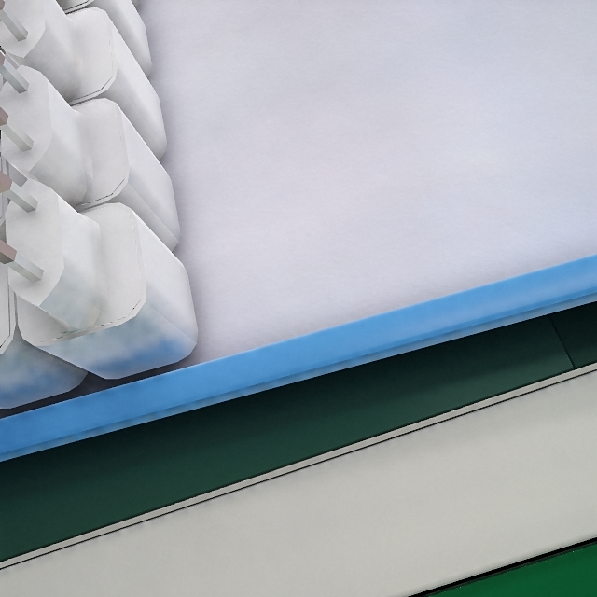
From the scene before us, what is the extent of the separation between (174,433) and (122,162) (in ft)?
0.271

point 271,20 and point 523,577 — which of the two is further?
point 271,20

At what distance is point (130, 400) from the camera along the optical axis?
0.164 meters

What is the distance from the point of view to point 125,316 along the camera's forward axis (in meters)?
0.154

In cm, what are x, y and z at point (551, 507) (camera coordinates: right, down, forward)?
(6.7, 5.6, 16.4)

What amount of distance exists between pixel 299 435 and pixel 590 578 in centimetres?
8.6

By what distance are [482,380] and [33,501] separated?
143 millimetres

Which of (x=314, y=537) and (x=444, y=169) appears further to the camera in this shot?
(x=444, y=169)

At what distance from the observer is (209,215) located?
20.6cm

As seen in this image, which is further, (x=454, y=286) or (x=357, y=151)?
(x=357, y=151)

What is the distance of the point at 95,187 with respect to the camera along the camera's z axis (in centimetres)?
16.8

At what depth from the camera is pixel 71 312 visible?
0.481 feet

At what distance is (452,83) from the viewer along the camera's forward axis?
0.676ft

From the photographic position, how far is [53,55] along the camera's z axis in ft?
0.561

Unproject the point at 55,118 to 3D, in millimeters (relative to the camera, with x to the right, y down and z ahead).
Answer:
(-62, -46, 158)

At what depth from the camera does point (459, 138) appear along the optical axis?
198mm

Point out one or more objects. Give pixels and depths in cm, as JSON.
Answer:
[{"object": "charger", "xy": [129, 287], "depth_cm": 15.6}]

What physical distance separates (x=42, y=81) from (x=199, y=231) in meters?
0.066
